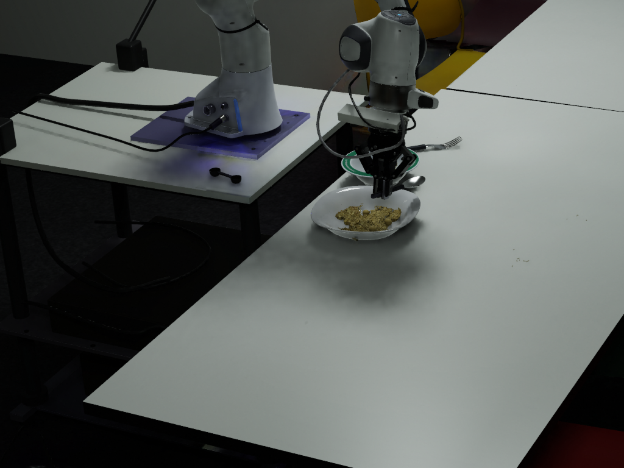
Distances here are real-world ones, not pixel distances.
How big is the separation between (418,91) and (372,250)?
1.073 ft

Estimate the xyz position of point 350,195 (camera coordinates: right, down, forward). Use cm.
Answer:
(7.9, -7.9, 339.7)

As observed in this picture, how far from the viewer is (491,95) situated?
12.845ft

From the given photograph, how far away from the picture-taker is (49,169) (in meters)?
3.665

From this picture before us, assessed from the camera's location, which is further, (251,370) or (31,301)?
(31,301)

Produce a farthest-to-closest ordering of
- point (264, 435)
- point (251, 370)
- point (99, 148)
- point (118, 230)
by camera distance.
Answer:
point (118, 230)
point (99, 148)
point (251, 370)
point (264, 435)

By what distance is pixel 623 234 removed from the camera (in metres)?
3.227

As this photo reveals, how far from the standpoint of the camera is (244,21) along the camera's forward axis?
11.674ft

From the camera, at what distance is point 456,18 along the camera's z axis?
4.946 m

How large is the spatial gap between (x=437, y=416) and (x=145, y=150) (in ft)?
3.996

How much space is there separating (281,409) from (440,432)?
0.273m

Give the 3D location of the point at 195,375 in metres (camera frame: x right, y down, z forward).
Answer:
(-0.200, 0.243, 2.857)

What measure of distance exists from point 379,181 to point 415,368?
50.6 cm

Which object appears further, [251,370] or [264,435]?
[251,370]

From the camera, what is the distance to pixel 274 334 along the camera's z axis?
296.4cm

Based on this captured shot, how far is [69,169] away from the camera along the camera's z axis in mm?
3637

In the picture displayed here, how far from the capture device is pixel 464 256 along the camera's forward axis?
319.0 centimetres

